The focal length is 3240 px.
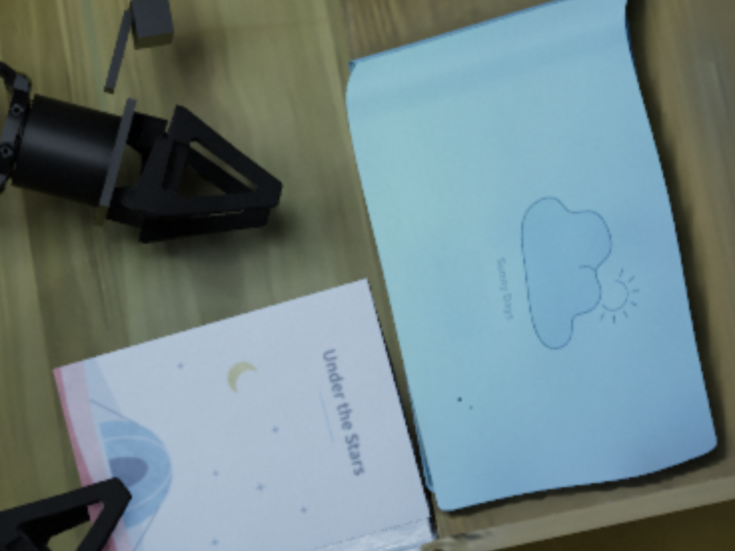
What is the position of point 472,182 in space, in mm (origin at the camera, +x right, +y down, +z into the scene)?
(53, -47, 1649)

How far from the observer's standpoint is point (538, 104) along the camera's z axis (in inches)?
64.89

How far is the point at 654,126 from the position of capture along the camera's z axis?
1.654m

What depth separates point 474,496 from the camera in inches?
64.08

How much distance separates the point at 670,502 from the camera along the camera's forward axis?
1.536 meters

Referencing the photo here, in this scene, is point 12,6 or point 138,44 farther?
point 12,6

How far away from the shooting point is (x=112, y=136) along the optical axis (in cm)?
190.8

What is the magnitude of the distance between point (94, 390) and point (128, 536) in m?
0.083

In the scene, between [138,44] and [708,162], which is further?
[138,44]

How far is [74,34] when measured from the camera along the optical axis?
207.0cm

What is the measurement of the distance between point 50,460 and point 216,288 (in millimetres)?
149

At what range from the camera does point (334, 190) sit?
2020mm

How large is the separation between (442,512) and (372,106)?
21.0 centimetres

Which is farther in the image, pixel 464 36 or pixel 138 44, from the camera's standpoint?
pixel 138 44

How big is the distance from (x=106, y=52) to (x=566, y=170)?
1.669 ft

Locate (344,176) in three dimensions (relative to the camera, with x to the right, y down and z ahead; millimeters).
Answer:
(-14, -62, 2020)

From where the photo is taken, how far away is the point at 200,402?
1.777 meters
